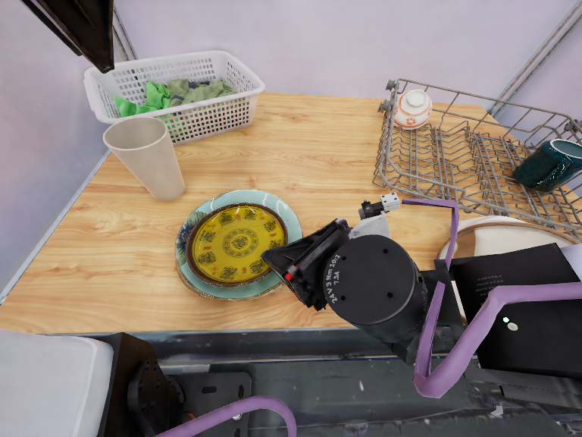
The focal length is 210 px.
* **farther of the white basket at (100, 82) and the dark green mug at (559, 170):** The white basket
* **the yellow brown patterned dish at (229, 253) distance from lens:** 31.8cm
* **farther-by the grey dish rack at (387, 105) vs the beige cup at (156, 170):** 18.8cm
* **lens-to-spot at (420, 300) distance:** 12.2cm
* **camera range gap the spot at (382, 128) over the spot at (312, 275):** 37.1cm
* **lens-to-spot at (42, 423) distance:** 9.2cm
